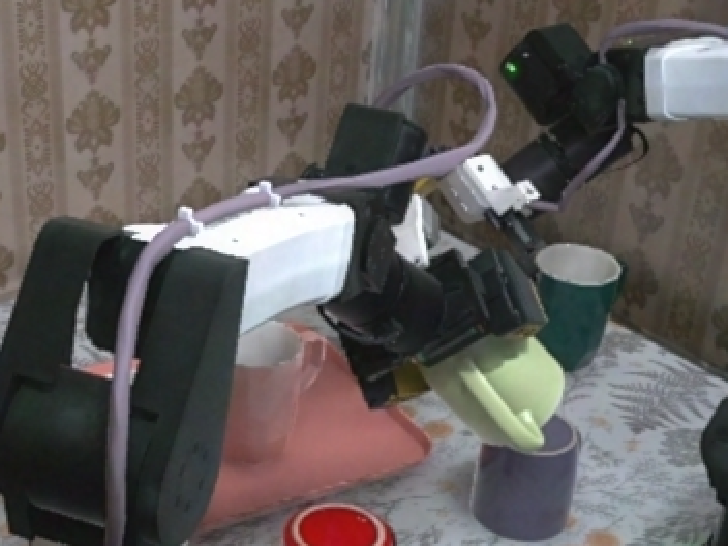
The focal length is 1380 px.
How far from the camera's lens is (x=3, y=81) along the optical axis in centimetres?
140.1

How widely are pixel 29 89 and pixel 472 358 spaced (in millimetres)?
676

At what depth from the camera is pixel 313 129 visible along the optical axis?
1.725 metres

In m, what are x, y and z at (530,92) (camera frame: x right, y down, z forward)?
(0.138, -0.150, 1.170)

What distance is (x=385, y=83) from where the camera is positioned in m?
1.741

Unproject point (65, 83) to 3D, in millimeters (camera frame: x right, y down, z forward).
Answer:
(-315, -199, 1452)

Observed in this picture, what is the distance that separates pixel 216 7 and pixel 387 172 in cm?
84.7

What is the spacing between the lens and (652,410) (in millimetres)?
1366

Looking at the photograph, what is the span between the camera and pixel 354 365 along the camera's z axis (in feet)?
3.158

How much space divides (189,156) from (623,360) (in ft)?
1.796

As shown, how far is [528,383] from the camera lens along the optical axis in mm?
985

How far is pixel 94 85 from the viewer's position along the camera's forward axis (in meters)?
1.478

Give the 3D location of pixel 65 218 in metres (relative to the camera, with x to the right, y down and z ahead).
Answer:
(-0.131, -0.024, 0.599)

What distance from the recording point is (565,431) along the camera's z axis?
3.839ft

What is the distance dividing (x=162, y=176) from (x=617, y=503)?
0.663 m

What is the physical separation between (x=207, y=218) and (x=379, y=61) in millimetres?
1138

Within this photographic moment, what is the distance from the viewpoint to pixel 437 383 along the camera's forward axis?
98.2 centimetres
